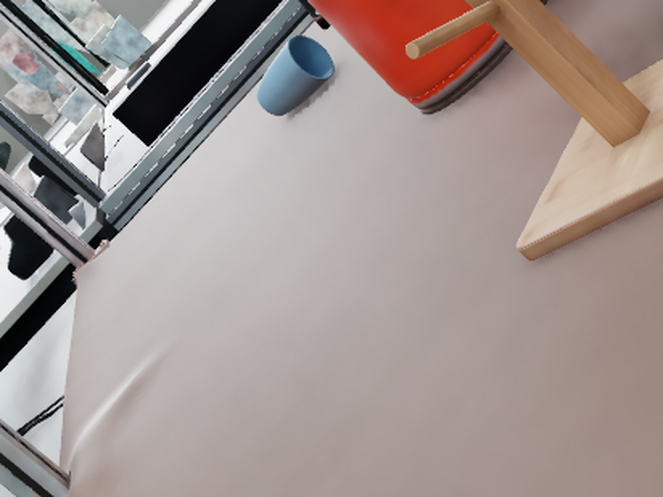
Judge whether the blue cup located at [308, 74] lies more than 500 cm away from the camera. No
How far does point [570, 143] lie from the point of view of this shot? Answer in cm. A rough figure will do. ~103 cm
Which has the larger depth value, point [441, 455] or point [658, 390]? Point [441, 455]
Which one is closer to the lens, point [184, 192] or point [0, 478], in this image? Point [0, 478]
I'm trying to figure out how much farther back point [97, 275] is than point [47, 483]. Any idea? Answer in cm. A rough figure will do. ~103 cm
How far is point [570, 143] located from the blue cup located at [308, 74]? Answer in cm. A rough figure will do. ~103 cm
